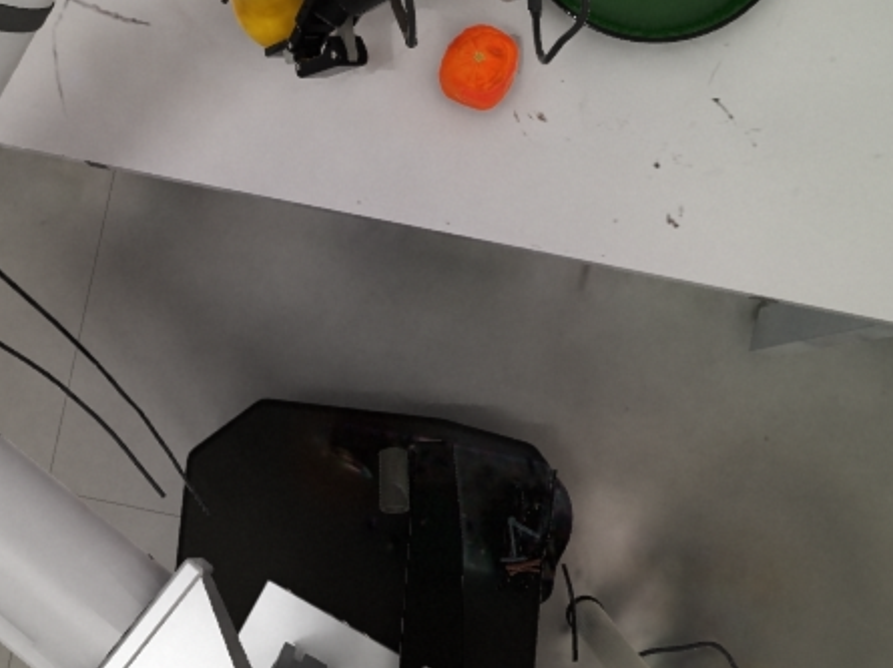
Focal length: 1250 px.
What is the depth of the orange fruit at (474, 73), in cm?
101.2
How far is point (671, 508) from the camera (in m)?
1.563
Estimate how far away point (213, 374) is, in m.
1.600
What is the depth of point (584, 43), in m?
1.025
